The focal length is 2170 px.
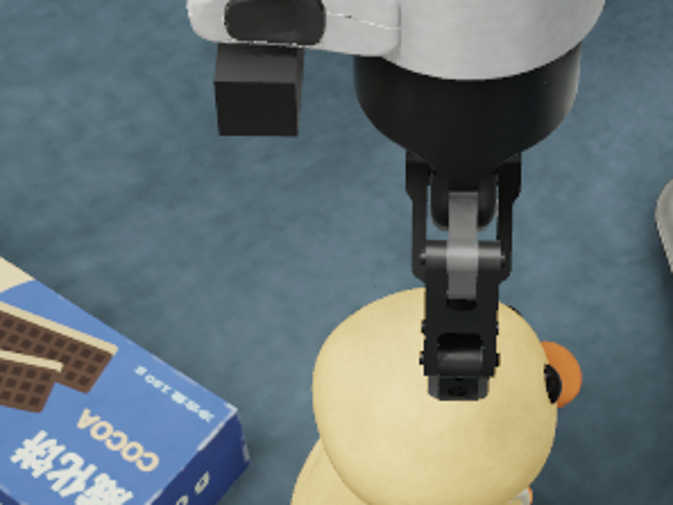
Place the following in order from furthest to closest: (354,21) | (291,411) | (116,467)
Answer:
1. (291,411)
2. (116,467)
3. (354,21)

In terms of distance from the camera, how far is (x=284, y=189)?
1.142m

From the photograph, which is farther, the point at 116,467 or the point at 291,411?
the point at 291,411

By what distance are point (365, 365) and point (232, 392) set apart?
23.5cm

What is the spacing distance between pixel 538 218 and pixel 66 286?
24.5 centimetres

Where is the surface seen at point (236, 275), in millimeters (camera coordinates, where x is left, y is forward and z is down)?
(51, 1109, 12)

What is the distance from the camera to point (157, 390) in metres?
1.009

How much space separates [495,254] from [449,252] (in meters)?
0.014

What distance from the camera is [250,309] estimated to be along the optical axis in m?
1.095

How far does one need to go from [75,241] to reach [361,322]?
311 millimetres

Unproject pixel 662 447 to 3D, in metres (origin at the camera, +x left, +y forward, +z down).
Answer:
(-0.156, 1.035, 0.093)

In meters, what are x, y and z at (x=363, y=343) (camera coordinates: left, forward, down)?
(-0.011, 0.844, 0.035)

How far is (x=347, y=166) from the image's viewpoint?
1150 millimetres

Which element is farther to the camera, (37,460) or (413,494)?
(37,460)

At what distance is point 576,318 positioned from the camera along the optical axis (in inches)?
42.65

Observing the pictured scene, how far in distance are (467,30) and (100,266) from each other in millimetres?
507

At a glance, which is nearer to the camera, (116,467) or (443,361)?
(443,361)

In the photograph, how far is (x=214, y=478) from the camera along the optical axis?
39.81 inches

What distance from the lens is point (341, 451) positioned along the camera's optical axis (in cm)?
85.2

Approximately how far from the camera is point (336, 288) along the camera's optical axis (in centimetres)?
110.1

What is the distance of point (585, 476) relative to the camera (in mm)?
1027

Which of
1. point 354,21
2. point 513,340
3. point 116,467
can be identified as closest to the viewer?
point 354,21

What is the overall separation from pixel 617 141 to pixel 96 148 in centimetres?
27.9
